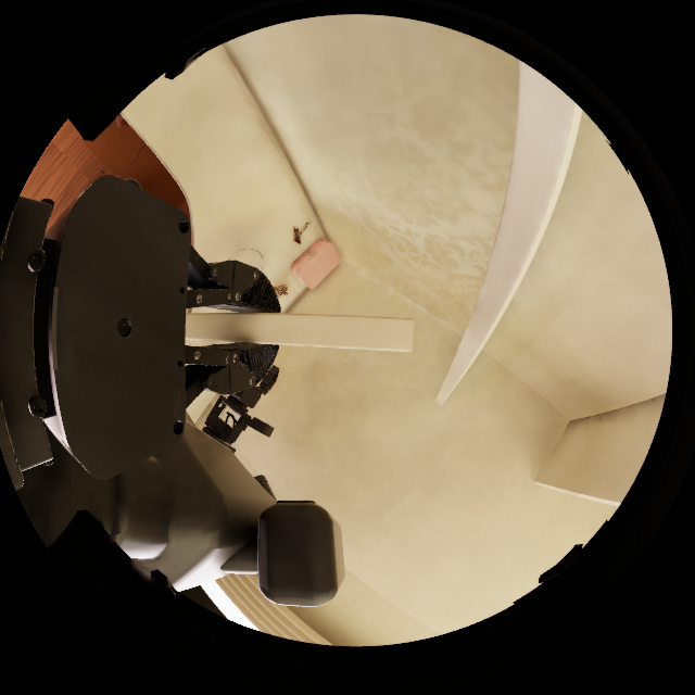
Can you tell how far the book at column 312, row 336 is from the camera?
a. 30.9 cm
b. 7.2 cm
c. 14.9 cm
=> c
Can you tell how far the pink jewelry box at column 310, row 266 is from the camera?
a. 123.4 cm
b. 76.4 cm
=> b
Can you tell how far the spot at column 371, row 238 is from the camera?
a. 38.2 cm
b. 94.7 cm
c. 60.2 cm
=> c
Can you tell how far the spot at column 475, row 404 is from the camera?
a. 130.8 cm
b. 88.0 cm
c. 39.8 cm
d. 59.2 cm
=> d
Can you tell how far the spot at column 496, row 466 is from the camera?
a. 85.8 cm
b. 51.9 cm
=> b
Can you tell how far the spot at column 532, row 310 is from the camera?
a. 36.3 cm
b. 69.9 cm
=> a
distance from camera to the spot at column 577, row 281?
a. 9.7 cm
b. 15.2 cm
c. 23.9 cm
=> c
